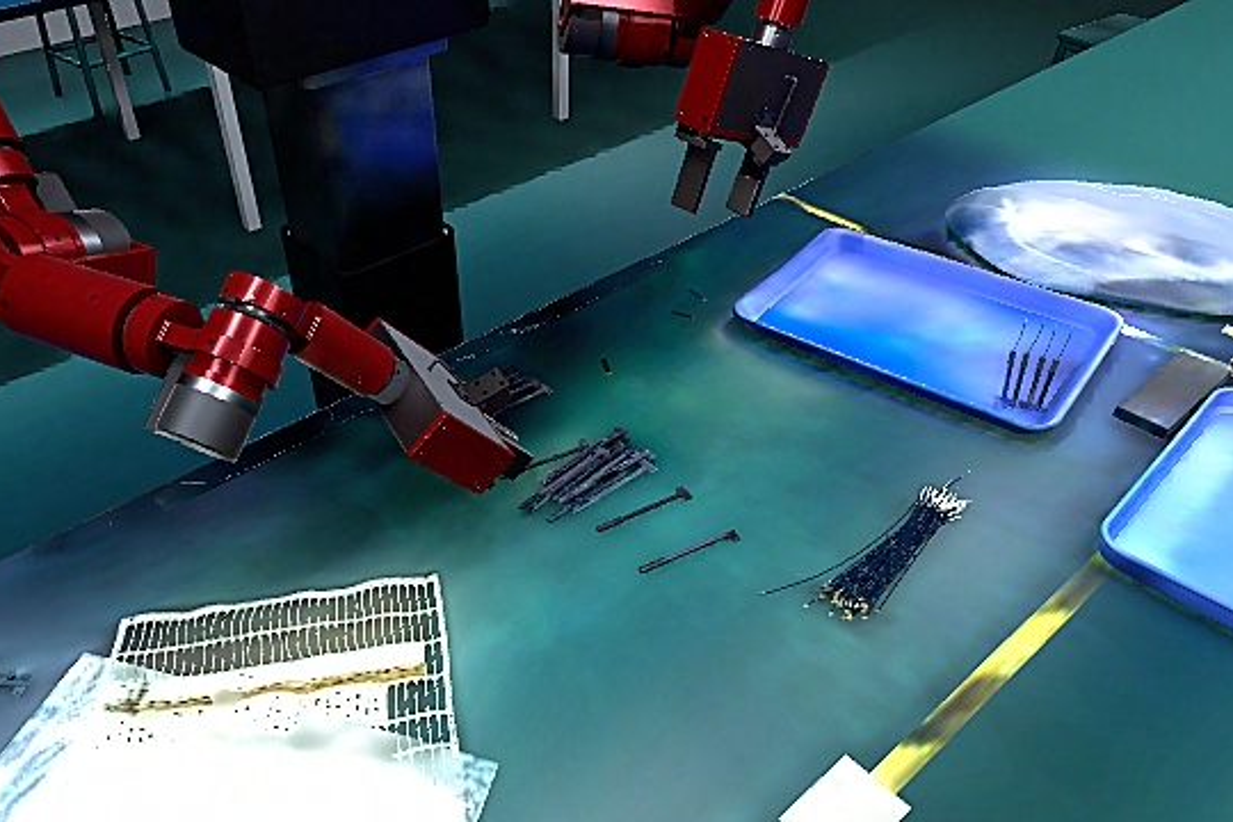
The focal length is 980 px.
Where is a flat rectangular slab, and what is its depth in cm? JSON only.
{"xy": [1174, 405], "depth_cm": 91.7}
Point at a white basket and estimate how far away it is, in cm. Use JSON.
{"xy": [186, 697], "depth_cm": 70.8}
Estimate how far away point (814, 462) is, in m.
0.890
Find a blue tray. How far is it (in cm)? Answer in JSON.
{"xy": [848, 304], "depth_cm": 108.9}
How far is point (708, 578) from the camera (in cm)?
78.5
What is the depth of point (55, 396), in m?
2.286
